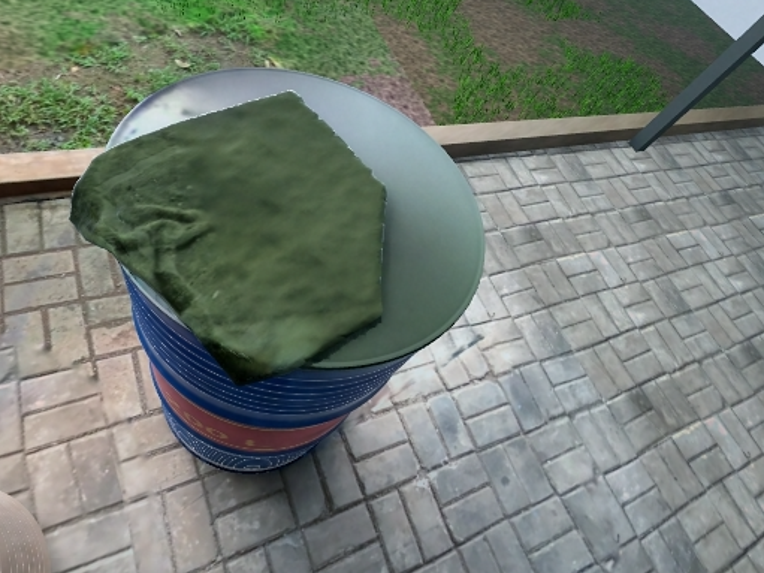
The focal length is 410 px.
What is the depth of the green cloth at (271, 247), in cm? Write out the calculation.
Real size ≈ 38.6 cm
Endpoints: (154, 130), (356, 332)
Apparent size = √((356 − 154)² + (332 − 130)²) = 286 px
Depth = focal length × real size ÷ apparent size = 410 × 38.6 ÷ 286 = 55.3 cm
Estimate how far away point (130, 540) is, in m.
1.065
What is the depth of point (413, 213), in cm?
64.6
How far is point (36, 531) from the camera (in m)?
0.987
